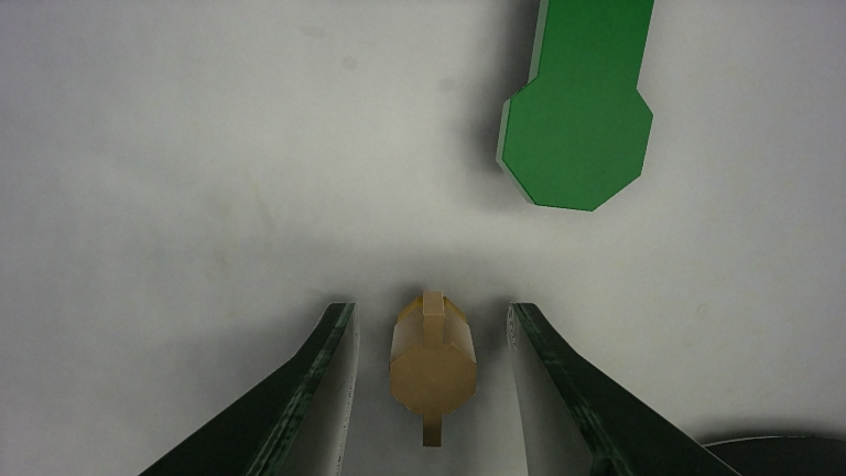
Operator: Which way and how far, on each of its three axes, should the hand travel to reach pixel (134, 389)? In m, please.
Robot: left: 0.10 m, then down: 0.02 m, then forward: 0.01 m
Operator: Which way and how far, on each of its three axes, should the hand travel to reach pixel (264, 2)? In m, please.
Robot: left: 0.04 m, then up: 0.09 m, then forward: 0.01 m
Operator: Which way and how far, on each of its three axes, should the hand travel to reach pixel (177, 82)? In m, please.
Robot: left: 0.07 m, then up: 0.07 m, then forward: 0.01 m
